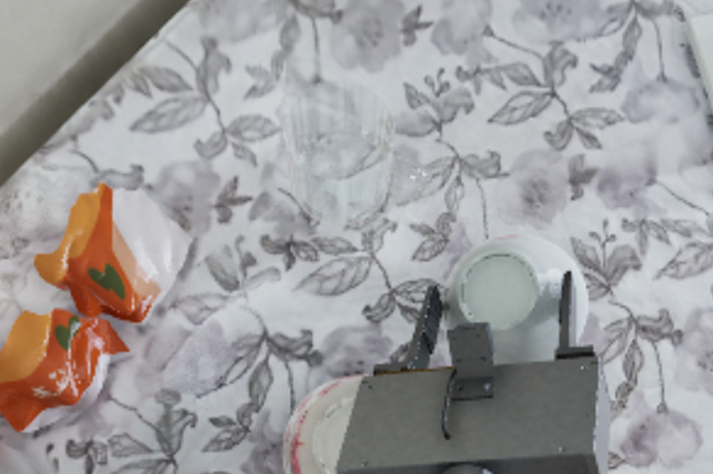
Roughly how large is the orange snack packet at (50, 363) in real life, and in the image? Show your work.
Physical size ≈ 9.5 cm
Edges: (2, 412), (97, 317)
Apparent size = √((97 - 2)² + (412 - 317)²) = 134 px
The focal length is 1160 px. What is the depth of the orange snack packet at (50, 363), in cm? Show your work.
Distance from the camera = focal length × physical size / apparent size = 1160 × 9.5 / 134 = 82.2 cm
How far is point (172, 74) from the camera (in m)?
0.946
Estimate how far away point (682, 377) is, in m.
0.950
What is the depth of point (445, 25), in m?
0.990
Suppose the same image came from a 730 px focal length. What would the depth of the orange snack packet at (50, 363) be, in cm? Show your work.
Distance from the camera = focal length × physical size / apparent size = 730 × 9.5 / 134 = 51.8 cm
